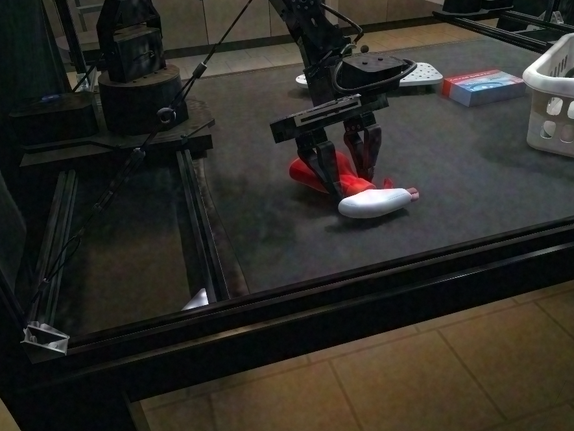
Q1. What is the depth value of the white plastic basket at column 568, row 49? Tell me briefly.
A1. Somewhere near 756 mm.

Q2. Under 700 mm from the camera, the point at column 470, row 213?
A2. yes

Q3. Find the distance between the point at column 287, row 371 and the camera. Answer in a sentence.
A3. I'd estimate 1264 mm.

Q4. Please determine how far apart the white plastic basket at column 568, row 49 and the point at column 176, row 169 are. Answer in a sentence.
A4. They're about 669 mm apart.

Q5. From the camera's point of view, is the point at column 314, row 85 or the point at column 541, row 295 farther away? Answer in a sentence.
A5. I think the point at column 541, row 295.

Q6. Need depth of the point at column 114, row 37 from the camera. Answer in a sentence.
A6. I'd say 639 mm.

